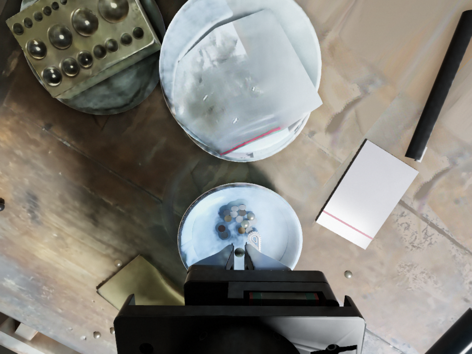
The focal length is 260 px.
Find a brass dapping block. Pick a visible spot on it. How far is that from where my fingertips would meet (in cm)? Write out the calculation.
Where the fingertips would meet: at (239, 251), depth ≈ 20.7 cm
Brass dapping block: at (57, 36), depth ≈ 16.6 cm
Forward = object depth - fingertip depth = 16.6 - 20.7 = -4.1 cm
Right of the fingertips ≈ -11.6 cm
Down from the fingertips ≈ -14.8 cm
Distance = √(forward² + right² + down²) = √((-4.1)² + (-11.6)² + (-14.8)²) = 19.2 cm
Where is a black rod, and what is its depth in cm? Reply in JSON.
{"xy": [450, 57], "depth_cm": 17.7}
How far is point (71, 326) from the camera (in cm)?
24.2
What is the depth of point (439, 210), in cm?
21.3
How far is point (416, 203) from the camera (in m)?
0.212
